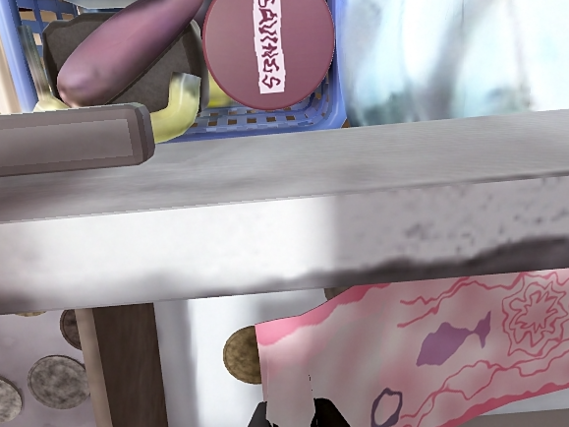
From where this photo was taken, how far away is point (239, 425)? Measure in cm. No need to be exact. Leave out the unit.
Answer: 17
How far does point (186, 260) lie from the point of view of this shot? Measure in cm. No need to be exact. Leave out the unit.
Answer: 8
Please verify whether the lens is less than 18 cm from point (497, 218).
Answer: Yes
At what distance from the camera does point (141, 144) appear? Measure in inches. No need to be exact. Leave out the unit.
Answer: 4
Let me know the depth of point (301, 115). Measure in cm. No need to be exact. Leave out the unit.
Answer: 38
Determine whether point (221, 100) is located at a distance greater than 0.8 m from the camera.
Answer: No
